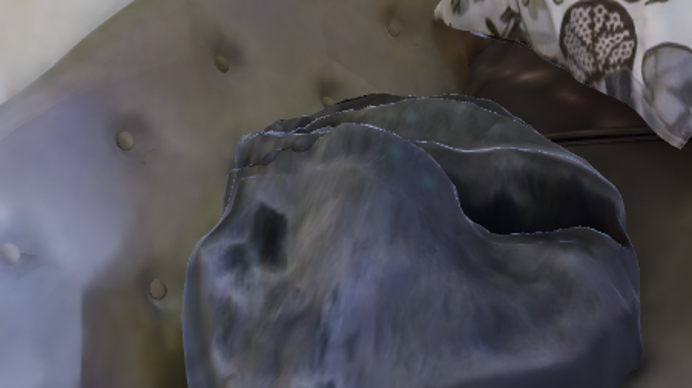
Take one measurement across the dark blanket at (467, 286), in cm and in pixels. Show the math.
Actual size ≈ 33.4 cm
Edge pixels: (184, 286), (637, 286)
Size in pixels = 637 − 184 = 453 px
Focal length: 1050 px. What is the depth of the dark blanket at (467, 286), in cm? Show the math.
Distance from the camera = focal length × actual size / size in pixels = 1050 × 33.4 / 453 = 77.4 cm
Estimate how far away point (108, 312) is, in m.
0.917
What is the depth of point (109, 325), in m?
0.915
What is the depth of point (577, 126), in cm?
111.5
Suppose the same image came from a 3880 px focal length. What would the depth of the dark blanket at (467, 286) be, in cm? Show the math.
Distance from the camera = focal length × actual size / size in pixels = 3880 × 33.4 / 453 = 286.1 cm
